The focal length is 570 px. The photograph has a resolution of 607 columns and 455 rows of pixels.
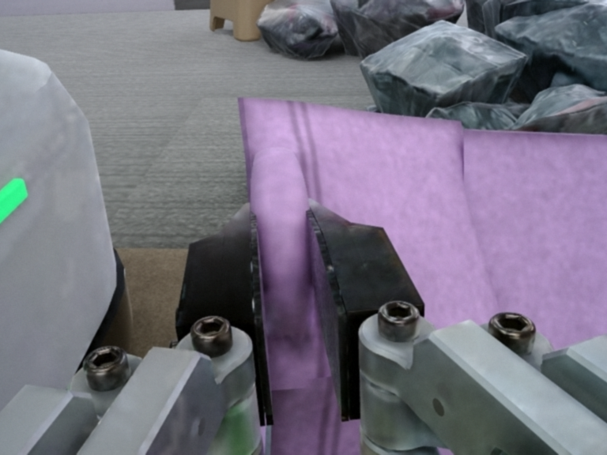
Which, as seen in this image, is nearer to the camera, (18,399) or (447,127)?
(18,399)

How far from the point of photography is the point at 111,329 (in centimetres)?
36.1

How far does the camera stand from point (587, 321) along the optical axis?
0.175 metres

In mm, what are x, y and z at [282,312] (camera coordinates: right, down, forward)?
(-5, 18, 122)

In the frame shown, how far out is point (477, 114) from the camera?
32.01 inches

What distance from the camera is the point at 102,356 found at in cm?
6.8

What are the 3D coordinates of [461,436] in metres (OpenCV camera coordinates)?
(0.016, 0.022, 0.060)

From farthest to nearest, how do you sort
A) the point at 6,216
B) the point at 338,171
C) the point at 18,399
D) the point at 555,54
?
the point at 555,54
the point at 6,216
the point at 338,171
the point at 18,399

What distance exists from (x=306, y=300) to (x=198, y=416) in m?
0.063

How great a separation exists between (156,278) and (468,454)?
1.802 ft

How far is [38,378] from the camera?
0.880 feet

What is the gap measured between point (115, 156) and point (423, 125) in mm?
857

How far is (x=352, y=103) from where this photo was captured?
1197 mm

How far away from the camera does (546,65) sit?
0.868 metres

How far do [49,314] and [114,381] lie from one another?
0.242m

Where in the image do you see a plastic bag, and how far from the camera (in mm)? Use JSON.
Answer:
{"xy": [476, 58], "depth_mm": 838}

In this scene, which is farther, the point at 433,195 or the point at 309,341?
the point at 433,195

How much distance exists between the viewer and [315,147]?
0.153m
